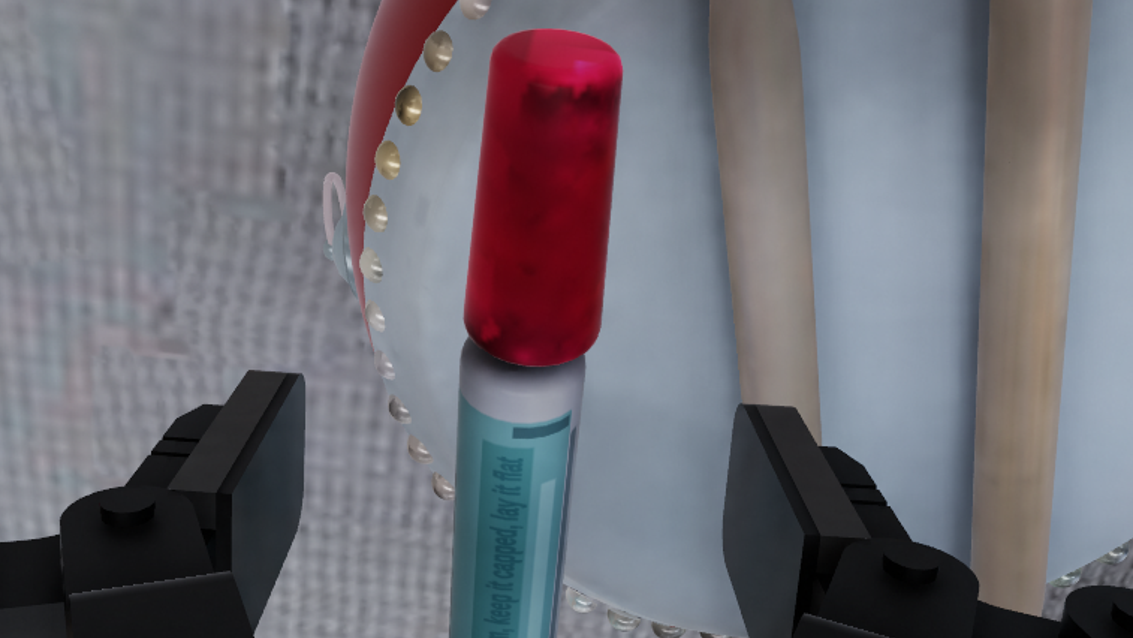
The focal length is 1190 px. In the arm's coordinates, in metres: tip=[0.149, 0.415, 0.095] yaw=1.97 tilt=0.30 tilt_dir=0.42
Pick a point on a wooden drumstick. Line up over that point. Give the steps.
Wooden drumstick: pixel (1034, 282)
Where the gripper would land: (515, 443)
Error right in the picture ≈ 0.094 m
Error up in the picture ≈ -0.011 m, ignoring height (the point only appears above the landing spot because of the viewpoint)
Picture right, in the arm's axes = (cos(yaw), sin(yaw)) = (cos(1.97), sin(1.97)) = (-0.389, 0.921)
Picture up, in the arm's axes = (-sin(yaw), cos(yaw)) = (-0.921, -0.389)
Move = error right × picture right + error up × picture up = 0.094 × (-0.389, 0.921) + (-0.011) × (-0.921, -0.389) = (-0.026, 0.091) m
New position = tip + move = (0.149, 0.415) + (-0.026, 0.091) = (0.123, 0.506) m
Length of the move = √((-0.026)² + 0.091²) = 0.095 m
Lined up already (within 0.02 m)? 0.095 ≥ 0.02, so no
